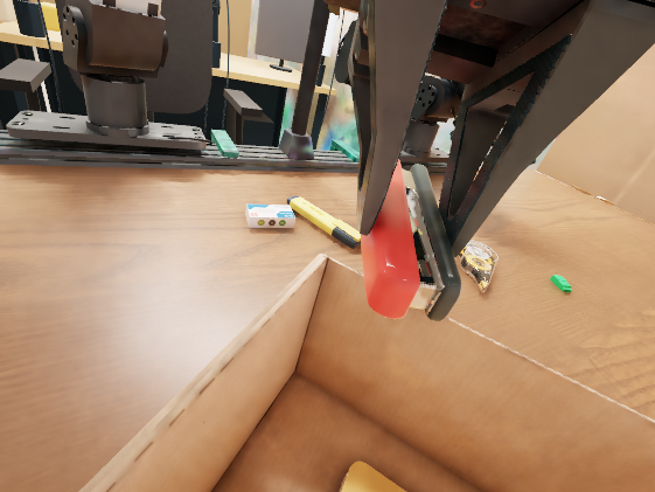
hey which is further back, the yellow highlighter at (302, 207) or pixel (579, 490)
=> the yellow highlighter at (302, 207)
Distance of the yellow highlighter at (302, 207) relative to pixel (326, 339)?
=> 227 mm
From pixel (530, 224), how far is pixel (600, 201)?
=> 436 mm
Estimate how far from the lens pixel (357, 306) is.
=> 167 mm
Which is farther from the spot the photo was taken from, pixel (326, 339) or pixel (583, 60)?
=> pixel (326, 339)
